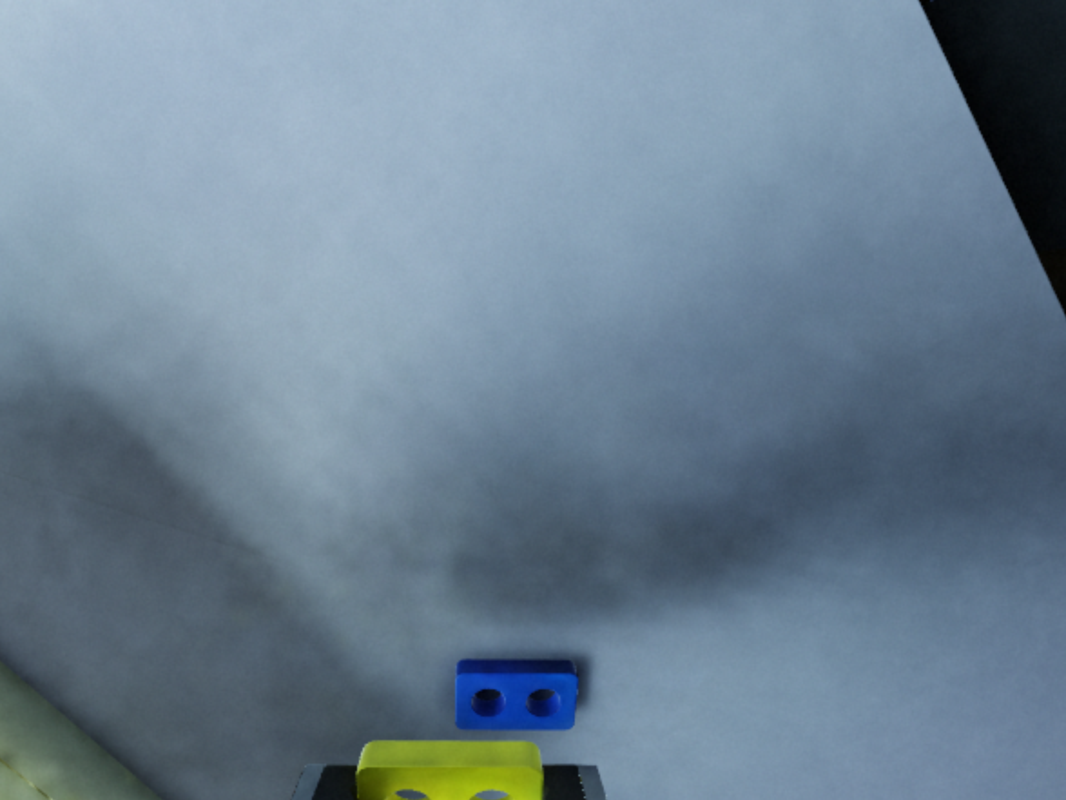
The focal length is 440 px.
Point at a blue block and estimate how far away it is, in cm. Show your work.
Pixel: (517, 695)
Edge pixels: (455, 694), (576, 694)
Span in pixels = 576 - 455 = 121 px
Physical span: about 4.4 cm
Depth = focal length * physical span / span in pixels = 440 * 4.4 / 121 = 16.0 cm
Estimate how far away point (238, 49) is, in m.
0.110
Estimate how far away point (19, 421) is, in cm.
13.7
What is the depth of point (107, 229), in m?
0.121
